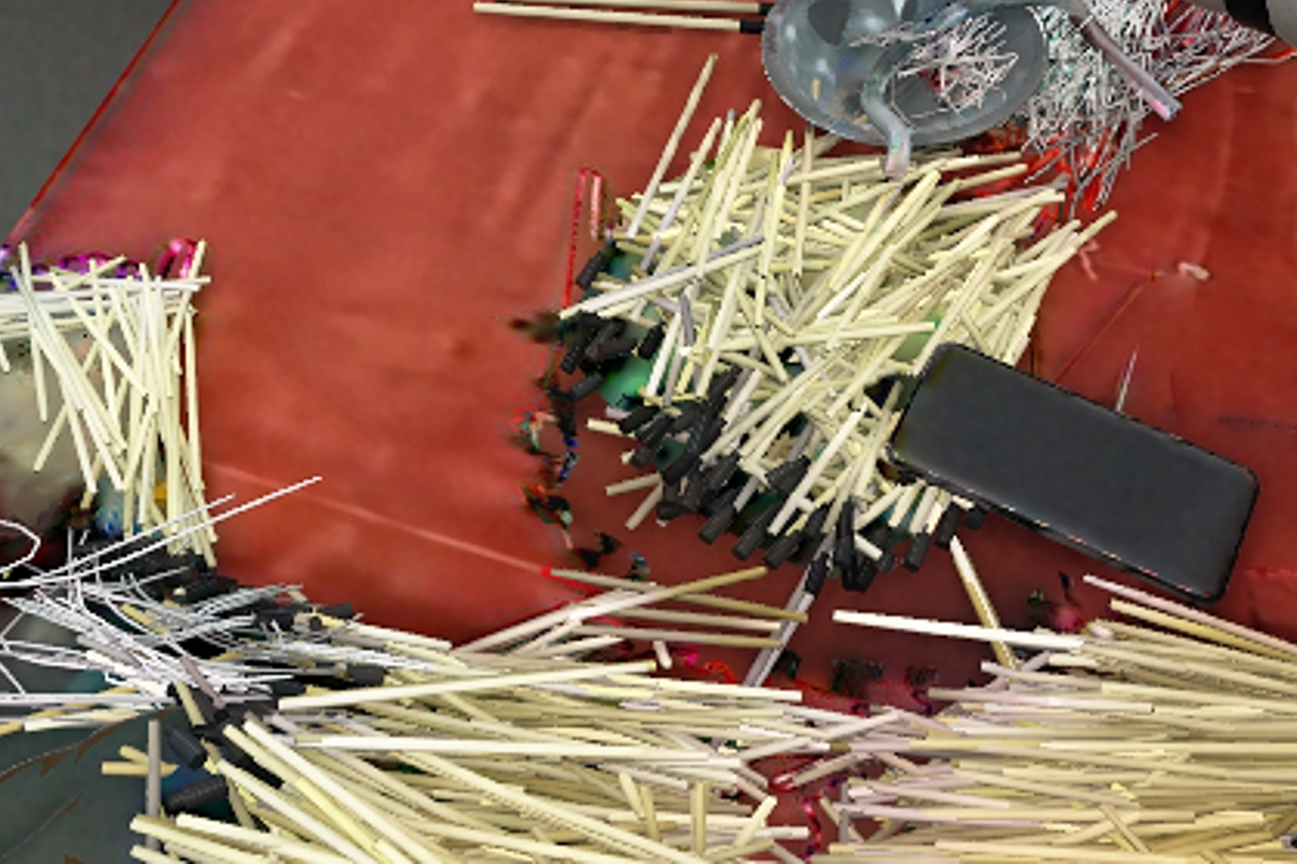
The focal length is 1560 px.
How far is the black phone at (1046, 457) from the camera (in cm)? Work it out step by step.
Actual span ≈ 17.2 cm
Edge pixels: (910, 397), (1240, 544)
Apparent span = sqrt((1240 - 910)^2 + (544 - 397)^2) = 361 px
Distance = focal length * actual span / apparent span = 1560 * 17.2 / 361 = 74.3 cm
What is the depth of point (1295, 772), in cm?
62.6
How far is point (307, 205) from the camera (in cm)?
97.0
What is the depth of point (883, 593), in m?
0.768
